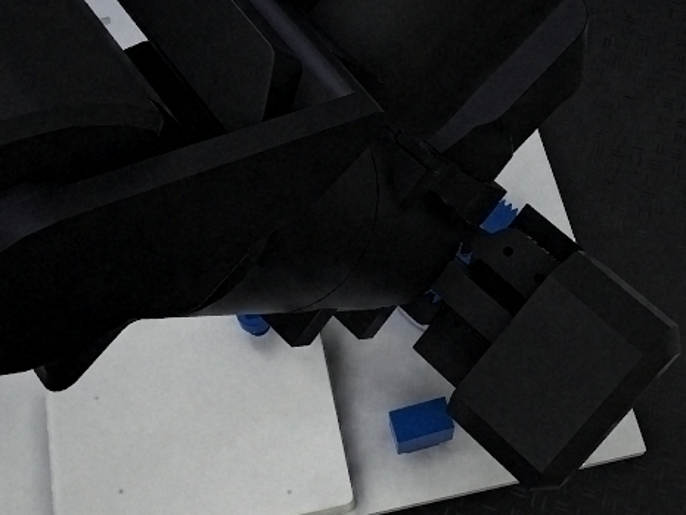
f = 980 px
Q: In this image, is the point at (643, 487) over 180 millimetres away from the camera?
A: Yes
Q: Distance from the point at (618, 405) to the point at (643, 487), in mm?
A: Around 121 millimetres
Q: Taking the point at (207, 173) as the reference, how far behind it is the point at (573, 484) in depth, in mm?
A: Around 226 millimetres
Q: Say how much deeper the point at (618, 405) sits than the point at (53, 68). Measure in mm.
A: Around 131 millimetres
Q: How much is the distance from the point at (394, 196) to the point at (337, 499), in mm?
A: Around 152 millimetres
